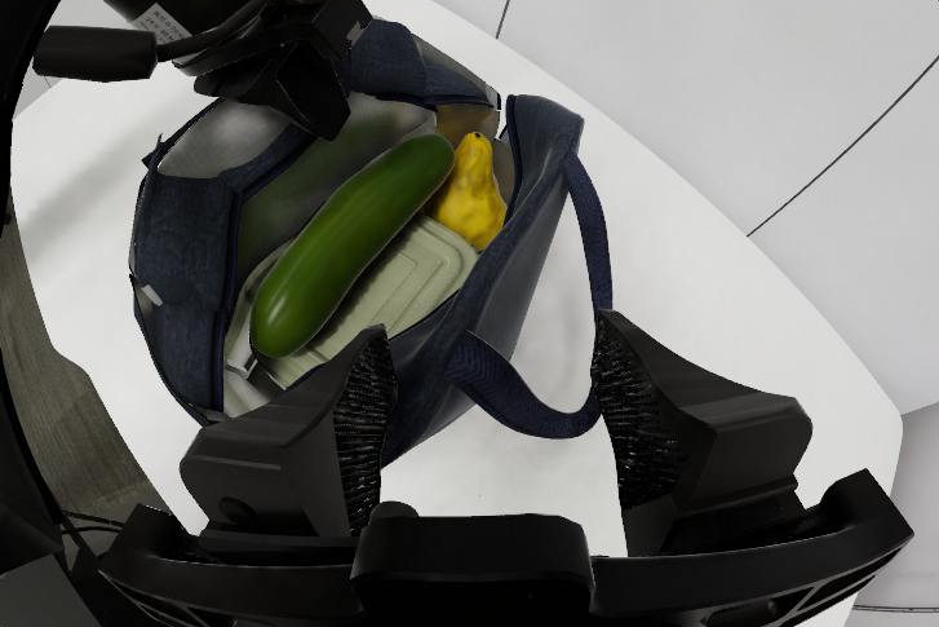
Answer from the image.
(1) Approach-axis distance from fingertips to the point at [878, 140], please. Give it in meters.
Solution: 0.185 meters
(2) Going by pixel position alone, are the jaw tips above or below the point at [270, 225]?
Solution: below
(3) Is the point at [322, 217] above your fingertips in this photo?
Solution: yes
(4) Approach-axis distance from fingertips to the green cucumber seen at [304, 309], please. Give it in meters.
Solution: 0.064 meters
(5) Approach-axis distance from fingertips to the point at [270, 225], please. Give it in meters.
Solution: 0.097 meters
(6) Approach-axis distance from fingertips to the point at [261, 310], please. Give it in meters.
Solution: 0.057 meters
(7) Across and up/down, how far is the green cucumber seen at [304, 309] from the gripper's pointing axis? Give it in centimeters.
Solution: left 9.1 centimeters, then down 2.3 centimeters
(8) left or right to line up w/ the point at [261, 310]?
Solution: left
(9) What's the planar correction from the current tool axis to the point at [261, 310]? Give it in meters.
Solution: left 0.112 meters, then down 0.021 meters
